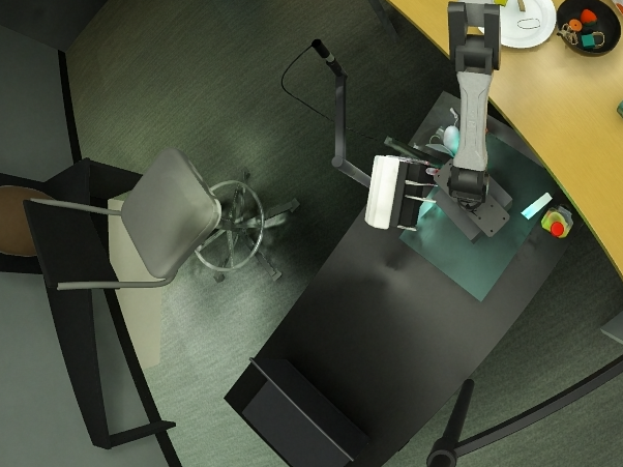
The black bowl near (614, 30) lies at a distance from the chair near (185, 221) of about 60.5 inches.
From the black box near (308, 424) to the point at (358, 356) it is 10.5 inches.
The photo places the point at (358, 356) at a depth of 44.7 inches.
Between the point at (378, 443) and the point at (321, 316), the distance is 16.5 inches.
The distance from the camera to the black box near (308, 424) is 45.6 inches.
The vector from the point at (571, 144) to the point at (339, 94) has a length of 22.4 inches.
The point at (361, 420) and the point at (558, 68) sit about 42.7 inches from each other.
As far as I can tell, the chair near (185, 221) is 60.4 inches from the camera.
